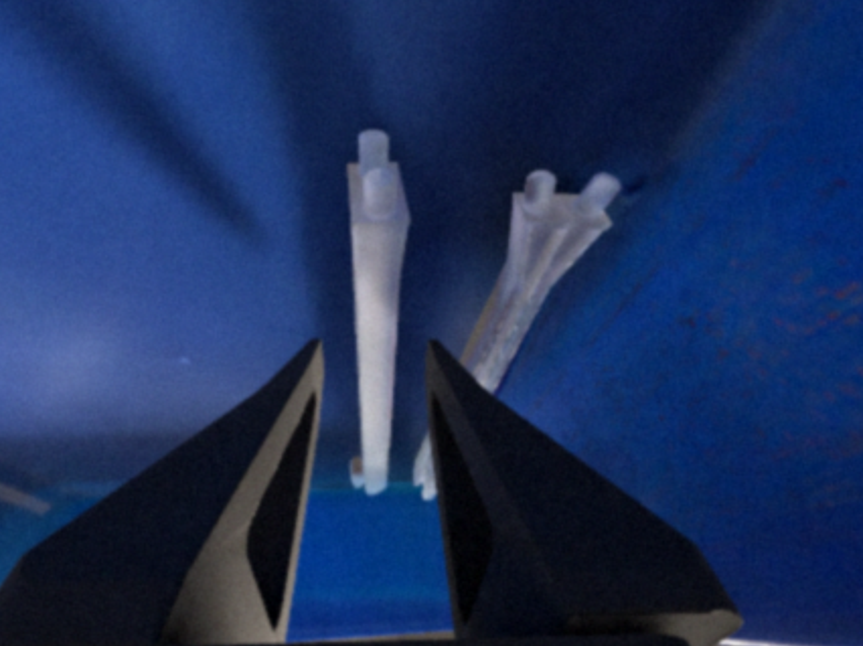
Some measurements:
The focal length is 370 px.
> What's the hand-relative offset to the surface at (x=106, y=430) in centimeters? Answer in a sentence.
It's 13.7 cm left, 8.4 cm down and 3.9 cm forward.
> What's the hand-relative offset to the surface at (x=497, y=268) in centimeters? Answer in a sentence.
It's 3.8 cm right, 2.4 cm up and 1.1 cm forward.
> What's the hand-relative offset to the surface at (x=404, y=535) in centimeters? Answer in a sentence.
It's 1.6 cm right, 23.4 cm down and 5.4 cm forward.
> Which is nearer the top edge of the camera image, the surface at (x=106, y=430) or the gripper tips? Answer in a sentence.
The gripper tips are nearer the top of the camera image than the surface at (x=106, y=430).
